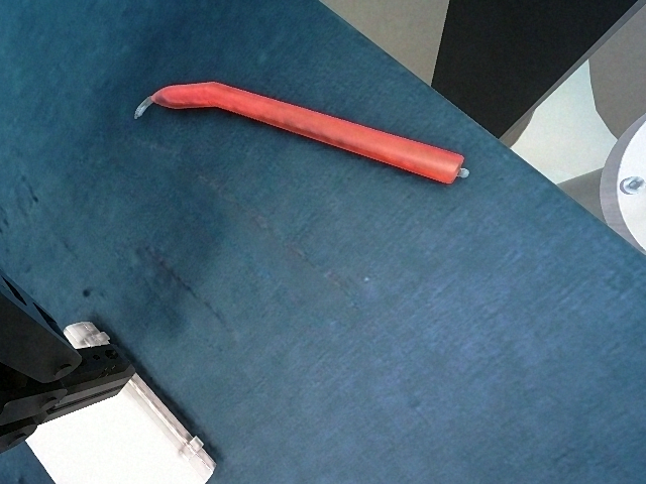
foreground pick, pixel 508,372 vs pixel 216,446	Pixel 508,372
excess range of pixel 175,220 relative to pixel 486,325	49 millimeters
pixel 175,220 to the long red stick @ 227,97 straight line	86 millimeters
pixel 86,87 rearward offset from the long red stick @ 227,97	48 millimeters
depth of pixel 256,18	164 millimeters
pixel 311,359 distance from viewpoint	155 millimeters
